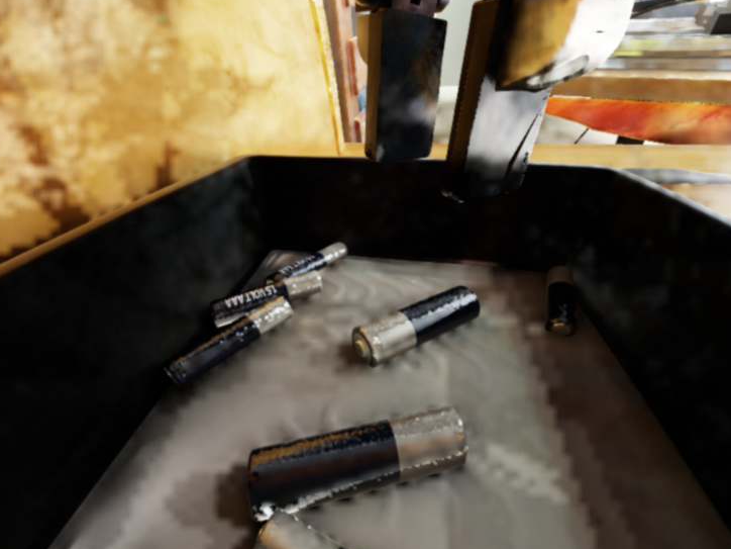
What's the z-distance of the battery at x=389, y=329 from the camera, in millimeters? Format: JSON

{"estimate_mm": 105}

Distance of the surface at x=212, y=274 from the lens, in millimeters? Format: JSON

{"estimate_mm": 126}

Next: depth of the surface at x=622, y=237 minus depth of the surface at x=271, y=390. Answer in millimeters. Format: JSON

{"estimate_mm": 24}

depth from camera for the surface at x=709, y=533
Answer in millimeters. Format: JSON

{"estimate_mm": 70}

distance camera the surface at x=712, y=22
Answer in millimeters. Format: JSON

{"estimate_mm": 445}

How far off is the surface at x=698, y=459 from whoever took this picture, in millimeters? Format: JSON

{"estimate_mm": 82}

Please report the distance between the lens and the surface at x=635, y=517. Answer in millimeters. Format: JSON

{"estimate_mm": 72}

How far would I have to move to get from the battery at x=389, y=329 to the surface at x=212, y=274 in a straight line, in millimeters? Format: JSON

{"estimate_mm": 71}

